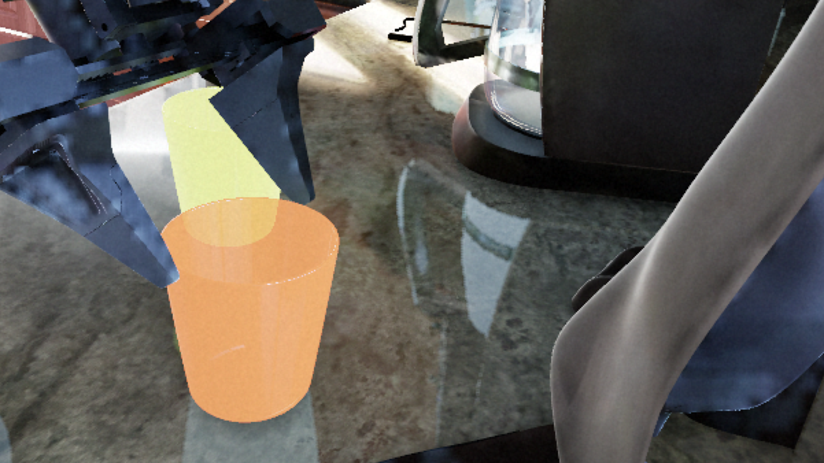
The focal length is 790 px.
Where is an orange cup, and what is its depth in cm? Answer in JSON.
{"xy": [235, 323], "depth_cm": 32.4}
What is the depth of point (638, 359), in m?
0.229
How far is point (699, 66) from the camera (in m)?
0.579
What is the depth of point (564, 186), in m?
0.625
